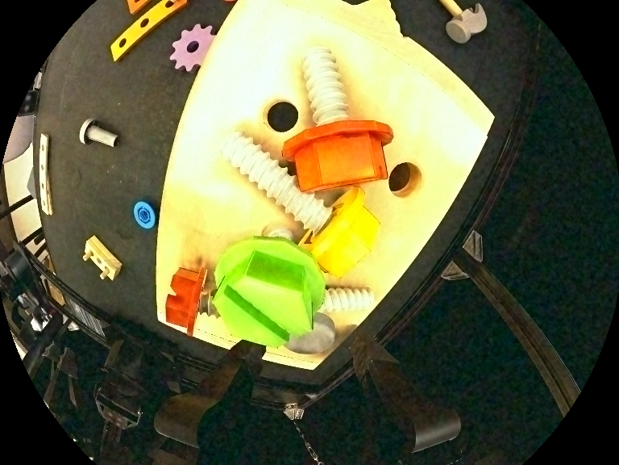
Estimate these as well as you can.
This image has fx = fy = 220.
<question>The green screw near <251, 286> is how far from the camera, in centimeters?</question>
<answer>4.7 cm.</answer>
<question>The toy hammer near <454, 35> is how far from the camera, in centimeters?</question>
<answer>12.2 cm.</answer>
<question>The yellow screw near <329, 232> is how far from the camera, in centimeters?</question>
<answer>5.8 cm.</answer>
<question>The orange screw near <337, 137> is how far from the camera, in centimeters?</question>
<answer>5.0 cm.</answer>
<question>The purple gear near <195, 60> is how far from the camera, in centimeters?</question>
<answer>13.8 cm.</answer>
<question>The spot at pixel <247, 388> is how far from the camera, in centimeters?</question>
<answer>8.9 cm.</answer>
